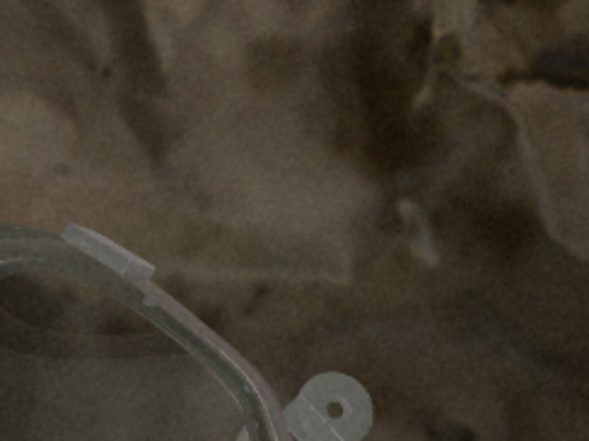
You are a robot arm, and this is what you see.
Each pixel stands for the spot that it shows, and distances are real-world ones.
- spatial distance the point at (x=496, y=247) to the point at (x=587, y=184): 3.1 cm
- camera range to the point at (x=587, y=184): 19.8 cm
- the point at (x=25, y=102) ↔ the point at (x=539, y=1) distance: 14.5 cm
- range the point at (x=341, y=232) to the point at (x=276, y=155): 2.9 cm
